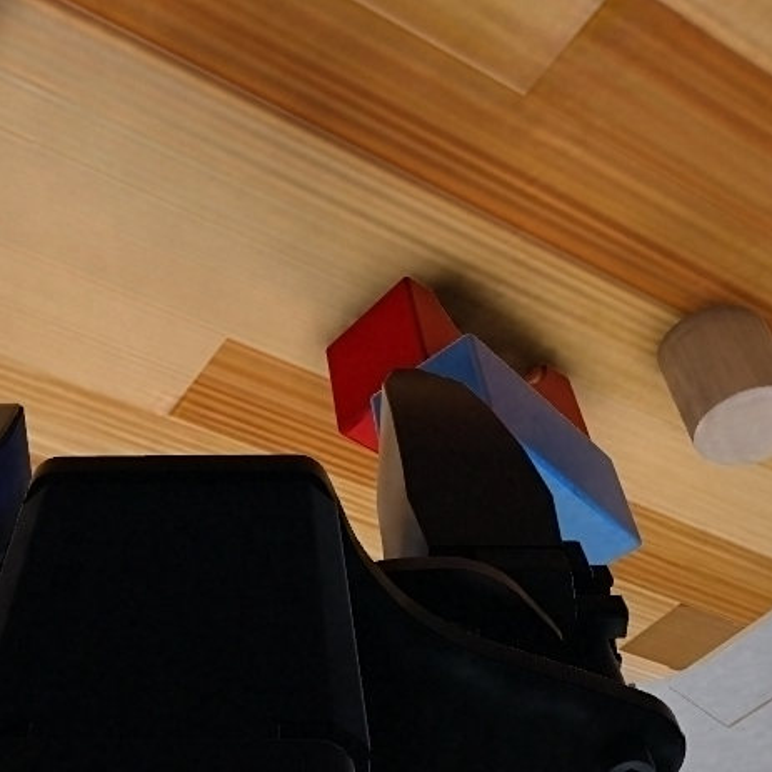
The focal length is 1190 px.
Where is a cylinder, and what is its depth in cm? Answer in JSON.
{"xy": [741, 394], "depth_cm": 27.8}
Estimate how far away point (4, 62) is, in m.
0.24
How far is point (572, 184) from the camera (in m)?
0.27
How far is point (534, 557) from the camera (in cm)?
13.5
